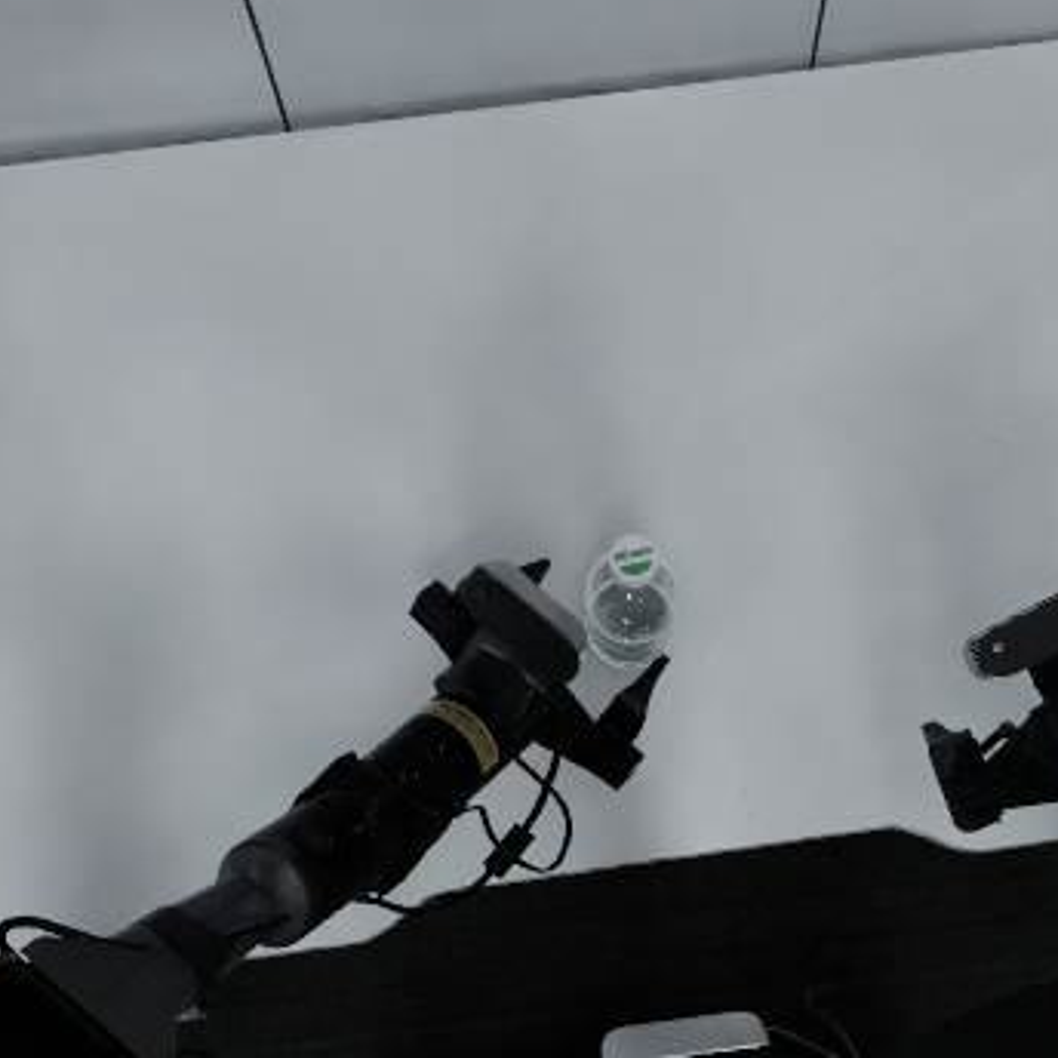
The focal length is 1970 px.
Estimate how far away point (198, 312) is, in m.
1.435
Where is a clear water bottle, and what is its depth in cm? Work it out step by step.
Position in the image: (647, 625)
Edges: (588, 607), (676, 612)
Apparent size = sqrt((676 - 588)**2 + (612 - 607)**2) = 88 px
Real size ~ 5.7 cm
Distance = focal length * real size / apparent size = 1970 * 5.7 / 88 = 127.6 cm
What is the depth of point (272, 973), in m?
2.008
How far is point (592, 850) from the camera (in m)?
1.323
